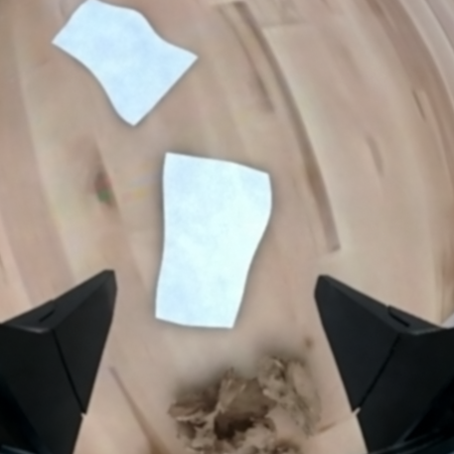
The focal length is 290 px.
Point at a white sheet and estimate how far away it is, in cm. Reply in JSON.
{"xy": [199, 281], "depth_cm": 17.6}
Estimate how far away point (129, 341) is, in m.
0.185
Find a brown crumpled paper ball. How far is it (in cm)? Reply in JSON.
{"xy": [207, 420], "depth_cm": 15.8}
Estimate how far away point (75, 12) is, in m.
0.148
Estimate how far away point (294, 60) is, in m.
0.157
